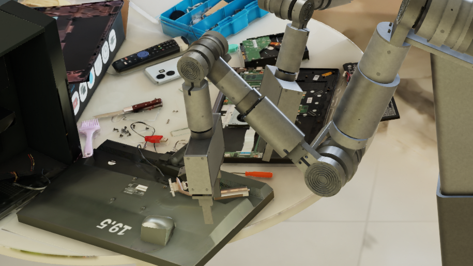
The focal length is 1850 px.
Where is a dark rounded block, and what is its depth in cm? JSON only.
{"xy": [154, 232], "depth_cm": 355.4}
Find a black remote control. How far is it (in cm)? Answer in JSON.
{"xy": [131, 62], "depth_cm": 418.2}
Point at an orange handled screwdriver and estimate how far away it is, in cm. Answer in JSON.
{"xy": [260, 174], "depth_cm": 374.6}
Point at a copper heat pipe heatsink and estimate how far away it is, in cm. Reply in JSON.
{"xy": [238, 192], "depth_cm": 363.0}
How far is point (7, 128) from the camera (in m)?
3.75
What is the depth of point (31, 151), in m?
3.92
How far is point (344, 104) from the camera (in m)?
3.33
